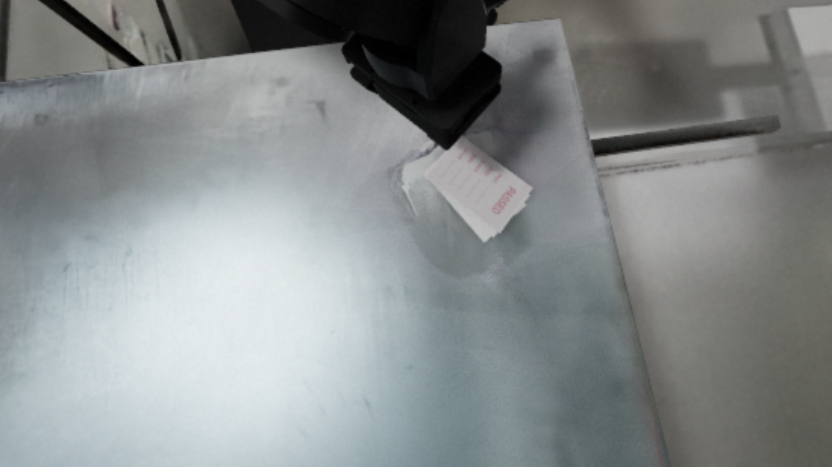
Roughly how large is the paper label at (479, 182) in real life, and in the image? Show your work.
Physical span ~ 8.9 cm
Edge pixels: (444, 156), (515, 209)
Span in the image = sqrt((515 - 444)**2 + (209 - 156)**2) = 89 px
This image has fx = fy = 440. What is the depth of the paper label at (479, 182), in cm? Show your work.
Distance = focal length * physical span / span in the image = 440 * 8.9 / 89 = 44.0 cm
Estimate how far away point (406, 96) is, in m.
0.304
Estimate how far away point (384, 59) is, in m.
0.259
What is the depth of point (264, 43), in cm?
108.9
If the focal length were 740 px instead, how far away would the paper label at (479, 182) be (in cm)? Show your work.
Distance = focal length * physical span / span in the image = 740 * 8.9 / 89 = 74.0 cm
